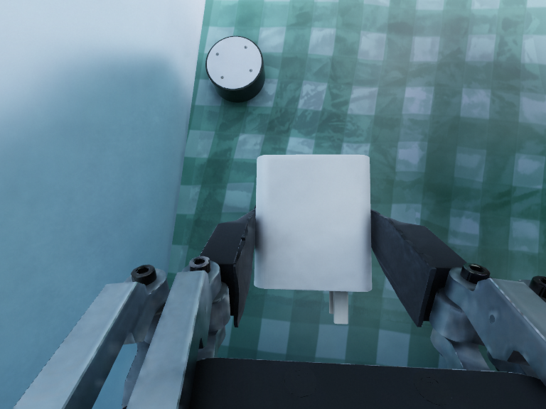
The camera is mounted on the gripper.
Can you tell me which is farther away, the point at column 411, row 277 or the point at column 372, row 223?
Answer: the point at column 372, row 223
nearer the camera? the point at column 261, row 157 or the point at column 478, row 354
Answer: the point at column 478, row 354
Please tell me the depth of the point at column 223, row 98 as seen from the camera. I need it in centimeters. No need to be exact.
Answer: 29 cm
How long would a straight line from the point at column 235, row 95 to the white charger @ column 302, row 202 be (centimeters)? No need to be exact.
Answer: 21 cm
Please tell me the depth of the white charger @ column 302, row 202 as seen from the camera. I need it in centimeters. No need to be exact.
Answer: 11 cm
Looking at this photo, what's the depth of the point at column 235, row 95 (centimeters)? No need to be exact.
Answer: 27 cm
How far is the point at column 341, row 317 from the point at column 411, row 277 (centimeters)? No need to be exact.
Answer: 5 cm
